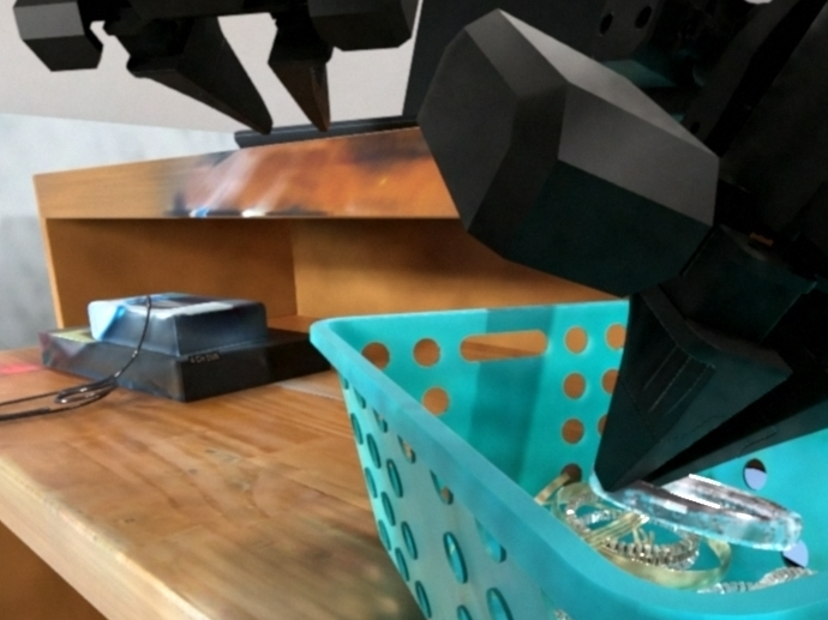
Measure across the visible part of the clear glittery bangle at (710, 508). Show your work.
Physical size ≈ 6.5 cm
Opposite edges: (589, 474), (801, 534)
Size in pixels = √((801 − 589)² + (534 − 474)²) = 220 px
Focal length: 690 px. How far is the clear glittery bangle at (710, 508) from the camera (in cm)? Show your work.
Distance = focal length × physical size ÷ size in pixels = 690 × 6.5 ÷ 220 = 20.4 cm
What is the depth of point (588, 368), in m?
0.399
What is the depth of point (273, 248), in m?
1.128
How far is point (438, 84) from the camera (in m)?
0.142
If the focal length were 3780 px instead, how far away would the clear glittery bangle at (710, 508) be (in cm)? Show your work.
Distance = focal length × physical size ÷ size in pixels = 3780 × 6.5 ÷ 220 = 111.7 cm
